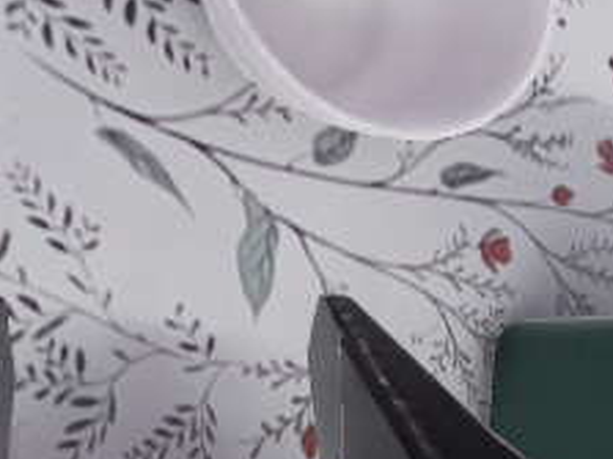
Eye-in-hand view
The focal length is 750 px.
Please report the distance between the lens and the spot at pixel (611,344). 25.0 centimeters
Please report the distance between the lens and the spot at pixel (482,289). 29.9 centimeters
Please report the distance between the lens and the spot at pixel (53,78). 22.1 centimeters
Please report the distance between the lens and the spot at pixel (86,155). 22.6 centimeters
